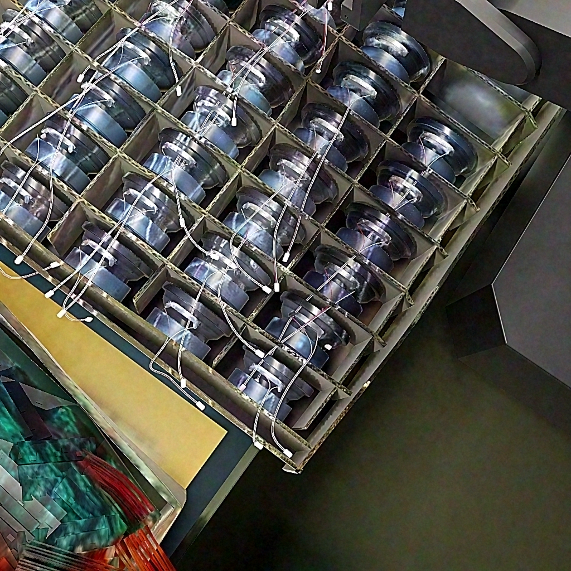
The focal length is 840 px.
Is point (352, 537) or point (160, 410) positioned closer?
point (160, 410)

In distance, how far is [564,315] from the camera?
1204 mm

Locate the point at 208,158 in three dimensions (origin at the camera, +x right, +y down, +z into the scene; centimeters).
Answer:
(-5.5, -9.0, 59.4)

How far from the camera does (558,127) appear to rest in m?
1.47

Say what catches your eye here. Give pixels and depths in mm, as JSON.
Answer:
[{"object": "speaker", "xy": [366, 93], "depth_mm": 624}]

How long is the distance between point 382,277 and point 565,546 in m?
0.99

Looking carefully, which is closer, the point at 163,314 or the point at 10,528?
the point at 10,528

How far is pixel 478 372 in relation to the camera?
4.553ft

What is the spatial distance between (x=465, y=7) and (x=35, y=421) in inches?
13.86

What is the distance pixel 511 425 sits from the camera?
1.42 meters

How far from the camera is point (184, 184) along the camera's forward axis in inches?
23.38

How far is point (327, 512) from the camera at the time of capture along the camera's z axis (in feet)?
4.45

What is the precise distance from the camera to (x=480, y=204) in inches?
25.80

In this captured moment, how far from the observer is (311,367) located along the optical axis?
57.0cm

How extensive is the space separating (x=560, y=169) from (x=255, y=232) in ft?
2.65

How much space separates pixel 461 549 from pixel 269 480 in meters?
0.34

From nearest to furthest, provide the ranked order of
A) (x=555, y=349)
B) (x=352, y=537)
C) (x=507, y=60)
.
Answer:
(x=507, y=60) < (x=555, y=349) < (x=352, y=537)

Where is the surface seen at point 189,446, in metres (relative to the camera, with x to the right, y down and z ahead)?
(-0.070, 0.117, 0.611)
